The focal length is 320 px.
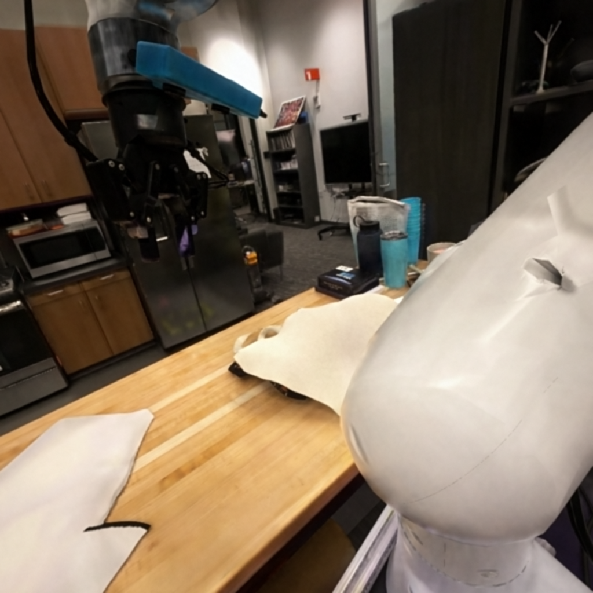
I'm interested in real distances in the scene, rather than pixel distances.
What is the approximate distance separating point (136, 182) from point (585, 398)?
15.18 inches

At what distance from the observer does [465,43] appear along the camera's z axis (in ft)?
3.807

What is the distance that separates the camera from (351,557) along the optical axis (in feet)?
2.271

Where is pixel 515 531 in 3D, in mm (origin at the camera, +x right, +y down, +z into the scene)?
(84, 90, 124)

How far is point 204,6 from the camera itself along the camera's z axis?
0.973 feet

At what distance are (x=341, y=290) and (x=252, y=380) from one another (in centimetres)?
44.2

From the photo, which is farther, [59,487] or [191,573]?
[59,487]

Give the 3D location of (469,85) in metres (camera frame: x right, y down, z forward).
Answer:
(0.642, -0.784, 1.202)

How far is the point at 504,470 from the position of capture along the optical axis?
115 millimetres

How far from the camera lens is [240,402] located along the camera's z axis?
0.706m

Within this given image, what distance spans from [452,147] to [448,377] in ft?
4.804

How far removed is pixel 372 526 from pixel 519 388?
1.589m

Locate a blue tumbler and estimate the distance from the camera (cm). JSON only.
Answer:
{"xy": [392, 254], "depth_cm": 103.9}

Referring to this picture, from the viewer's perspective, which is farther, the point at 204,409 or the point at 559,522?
the point at 204,409

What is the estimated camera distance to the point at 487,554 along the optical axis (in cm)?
23.6

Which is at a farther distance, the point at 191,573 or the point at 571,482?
the point at 191,573

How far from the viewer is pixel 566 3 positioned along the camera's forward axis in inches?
49.28

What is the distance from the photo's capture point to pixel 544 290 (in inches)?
4.90
